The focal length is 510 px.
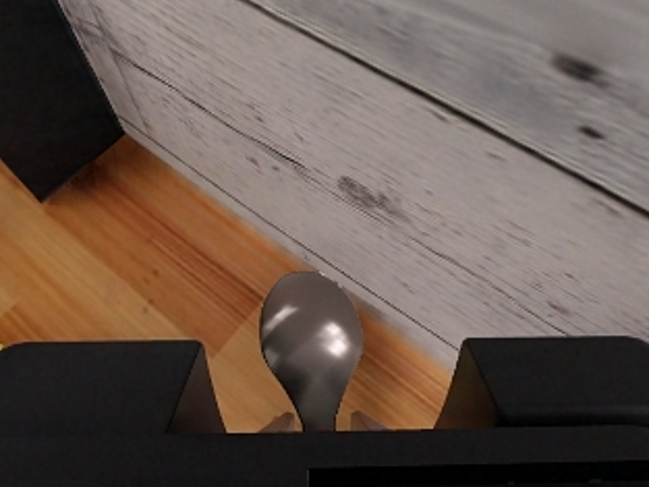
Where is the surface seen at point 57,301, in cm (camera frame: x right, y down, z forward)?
(-10.2, 2.1, 20.2)

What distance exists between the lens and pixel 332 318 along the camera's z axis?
161 mm

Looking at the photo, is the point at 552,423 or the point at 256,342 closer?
the point at 552,423

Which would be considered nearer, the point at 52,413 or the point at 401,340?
the point at 52,413

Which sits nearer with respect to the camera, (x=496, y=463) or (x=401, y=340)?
(x=496, y=463)

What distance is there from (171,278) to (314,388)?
84 mm

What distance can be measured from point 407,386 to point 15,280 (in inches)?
6.15

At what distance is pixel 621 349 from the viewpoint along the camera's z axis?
1.92 inches

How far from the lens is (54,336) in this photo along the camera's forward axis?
196 millimetres

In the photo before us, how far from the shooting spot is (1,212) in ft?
0.72

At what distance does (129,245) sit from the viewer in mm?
212

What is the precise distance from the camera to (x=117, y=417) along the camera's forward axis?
1.67 inches

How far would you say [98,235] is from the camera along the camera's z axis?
0.21 m

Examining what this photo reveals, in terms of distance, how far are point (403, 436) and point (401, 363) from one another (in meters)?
0.16

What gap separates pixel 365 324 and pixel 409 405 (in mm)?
32

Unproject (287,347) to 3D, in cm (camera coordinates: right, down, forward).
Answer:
(-1.1, 3.0, 15.4)

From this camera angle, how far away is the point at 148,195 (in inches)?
8.77
